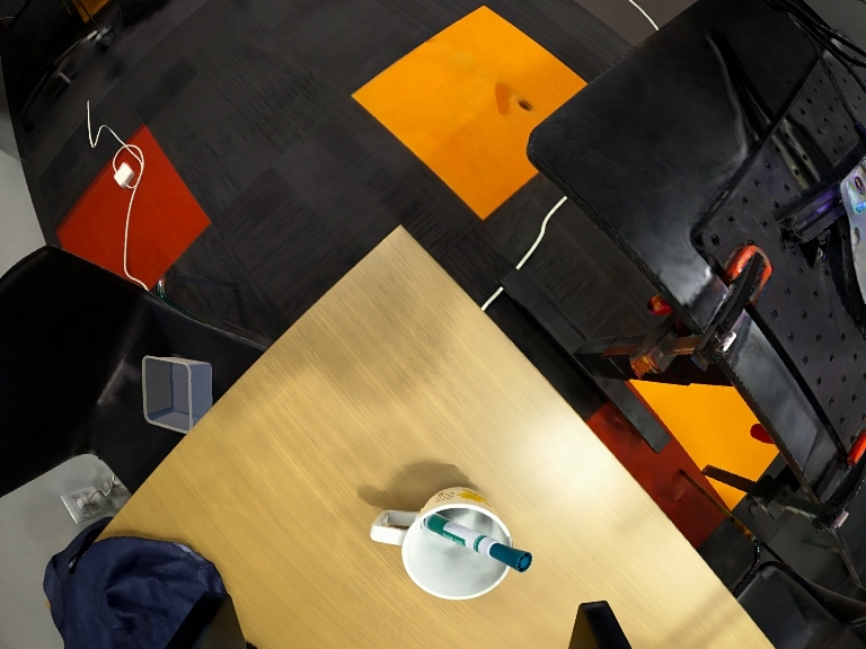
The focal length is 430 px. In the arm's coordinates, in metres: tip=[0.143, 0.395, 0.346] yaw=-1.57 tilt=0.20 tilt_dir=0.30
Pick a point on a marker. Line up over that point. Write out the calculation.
Marker: pixel (458, 530)
Where the gripper would land: (445, 428)
Offset right in the picture ≈ 0.014 m
Offset up in the picture ≈ -0.089 m
Picture right, in the arm's axes = (cos(yaw), sin(yaw)) = (cos(-1.57), sin(-1.57)) = (0.001, -1.000)
Picture up, in the arm's axes = (-sin(yaw), cos(yaw)) = (1.000, 0.001)
Move = offset right × picture right + offset up × picture up = 0.014 × (0.001, -1.000) + (-0.089) × (1.000, 0.001) = (-0.089, -0.014) m
New position = tip + move = (0.143, 0.395) + (-0.089, -0.014) = (0.054, 0.381) m
Distance to move = √((-0.089)² + (-0.014)²) = 0.090 m
Lined up already (within 0.02 m)? 0.090 ≥ 0.02, so no
